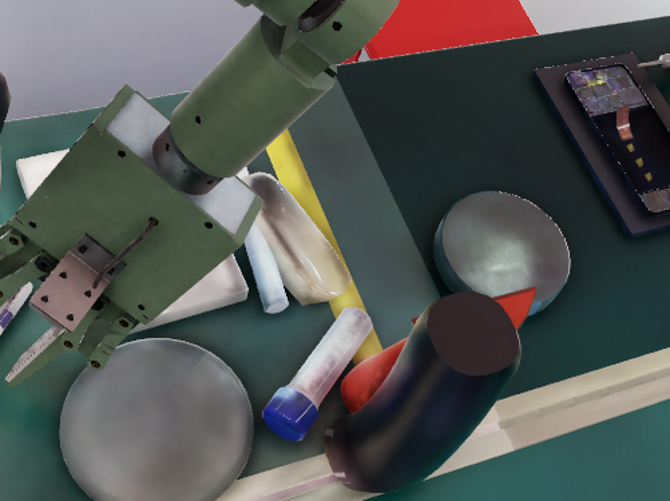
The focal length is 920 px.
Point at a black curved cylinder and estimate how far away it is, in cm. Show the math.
Pixel: (408, 405)
Edge pixels: (391, 369), (470, 434)
Apparent size = √((470 - 391)² + (434 - 369)²) = 102 px
Physical size ≈ 6.2 cm
Depth = focal length · physical size / apparent size = 920 · 6.2 / 102 = 55.9 cm
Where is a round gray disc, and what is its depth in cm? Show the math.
Pixel: (199, 420)
Edge pixels: (60, 428), (253, 428)
Apparent size = 253 - 60 = 193 px
Physical size ≈ 12.9 cm
Depth = focal length · physical size / apparent size = 920 · 12.9 / 193 = 61.5 cm
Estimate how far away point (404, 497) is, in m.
0.66
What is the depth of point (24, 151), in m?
0.73
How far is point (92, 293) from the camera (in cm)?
49.3
